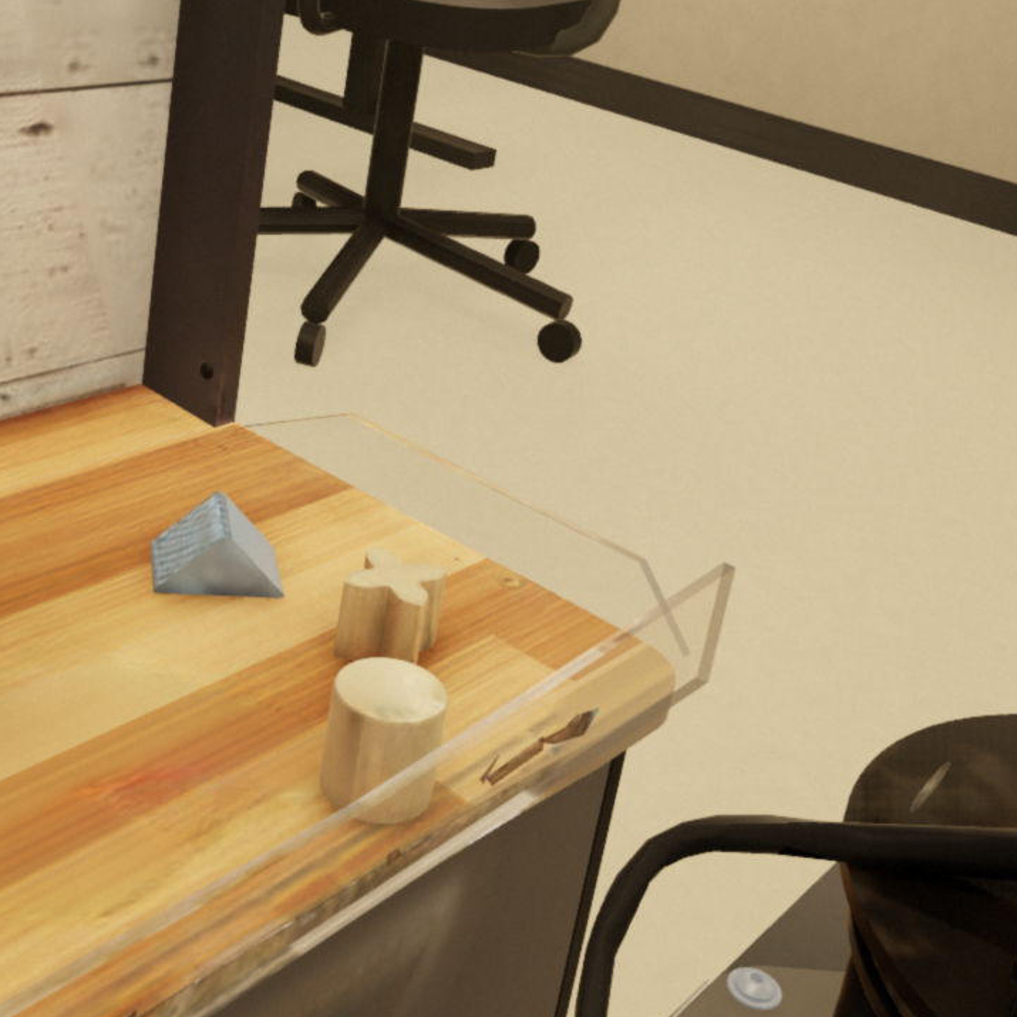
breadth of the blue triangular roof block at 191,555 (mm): 38
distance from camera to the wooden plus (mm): 460
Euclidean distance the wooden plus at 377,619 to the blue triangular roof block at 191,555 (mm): 62
